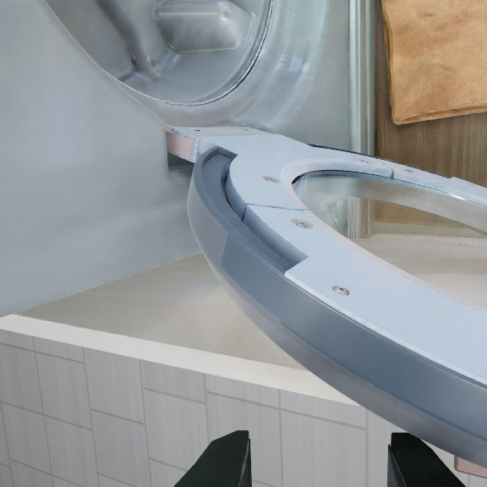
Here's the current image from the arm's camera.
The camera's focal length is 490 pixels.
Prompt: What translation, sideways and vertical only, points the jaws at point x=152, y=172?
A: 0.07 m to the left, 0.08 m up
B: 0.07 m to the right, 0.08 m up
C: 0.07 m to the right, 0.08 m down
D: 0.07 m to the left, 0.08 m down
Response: A

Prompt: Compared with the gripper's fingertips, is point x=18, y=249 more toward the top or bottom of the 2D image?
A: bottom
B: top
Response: B

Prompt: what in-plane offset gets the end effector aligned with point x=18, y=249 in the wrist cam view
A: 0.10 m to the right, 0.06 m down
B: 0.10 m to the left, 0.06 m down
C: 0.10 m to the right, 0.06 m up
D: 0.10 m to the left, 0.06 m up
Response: D

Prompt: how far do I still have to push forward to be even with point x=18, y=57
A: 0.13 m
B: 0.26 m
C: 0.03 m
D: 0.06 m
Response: C

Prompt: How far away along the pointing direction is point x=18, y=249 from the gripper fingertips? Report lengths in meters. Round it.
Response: 0.02 m

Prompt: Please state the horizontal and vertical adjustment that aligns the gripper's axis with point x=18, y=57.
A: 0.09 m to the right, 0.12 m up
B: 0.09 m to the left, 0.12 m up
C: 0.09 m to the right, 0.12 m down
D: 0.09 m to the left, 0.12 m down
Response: B

